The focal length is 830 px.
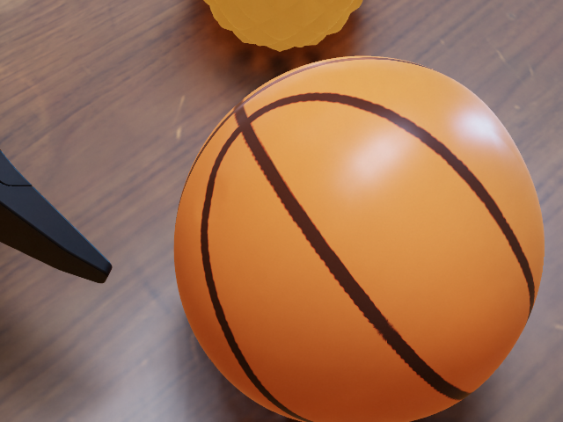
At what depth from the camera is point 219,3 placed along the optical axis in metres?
0.36

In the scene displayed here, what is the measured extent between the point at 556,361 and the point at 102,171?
196 millimetres

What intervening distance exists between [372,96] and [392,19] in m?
0.18

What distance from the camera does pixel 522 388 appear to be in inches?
12.11

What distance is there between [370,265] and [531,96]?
0.666 feet

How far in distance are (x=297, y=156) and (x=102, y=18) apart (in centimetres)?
20.6

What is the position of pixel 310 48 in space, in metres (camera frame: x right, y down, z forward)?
(0.013, -0.076, 0.387)

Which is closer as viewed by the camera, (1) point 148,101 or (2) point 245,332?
(2) point 245,332

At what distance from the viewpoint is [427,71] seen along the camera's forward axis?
244 mm

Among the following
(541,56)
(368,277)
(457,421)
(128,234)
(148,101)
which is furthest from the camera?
(541,56)

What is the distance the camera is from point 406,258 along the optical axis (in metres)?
0.21

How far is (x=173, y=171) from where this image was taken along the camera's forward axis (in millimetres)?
349

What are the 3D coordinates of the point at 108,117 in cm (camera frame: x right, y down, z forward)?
(-7.5, -4.1, 36.2)

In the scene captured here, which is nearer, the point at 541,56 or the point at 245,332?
the point at 245,332

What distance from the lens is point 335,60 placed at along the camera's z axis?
0.25 meters

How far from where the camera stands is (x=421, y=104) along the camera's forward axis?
0.745ft

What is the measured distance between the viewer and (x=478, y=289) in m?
0.22

